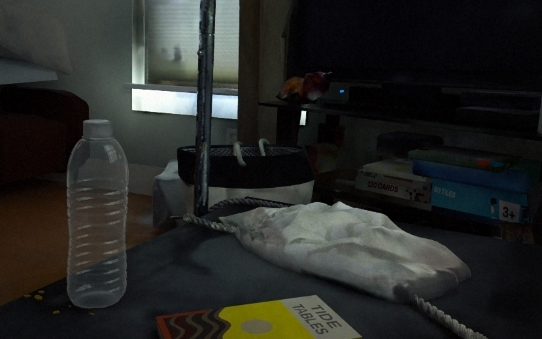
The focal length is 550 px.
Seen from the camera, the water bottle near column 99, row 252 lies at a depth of 56.4 cm.
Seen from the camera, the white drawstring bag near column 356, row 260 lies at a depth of 66.7 cm.
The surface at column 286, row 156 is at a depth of 170.0 cm.
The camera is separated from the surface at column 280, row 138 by 202.2 cm.
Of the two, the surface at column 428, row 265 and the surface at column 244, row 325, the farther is the surface at column 428, row 265.
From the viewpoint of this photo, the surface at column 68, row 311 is 56.9 cm away.
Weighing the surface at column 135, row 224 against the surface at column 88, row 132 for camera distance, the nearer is the surface at column 88, row 132.
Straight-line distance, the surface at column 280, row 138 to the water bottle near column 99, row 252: 148.6 cm.
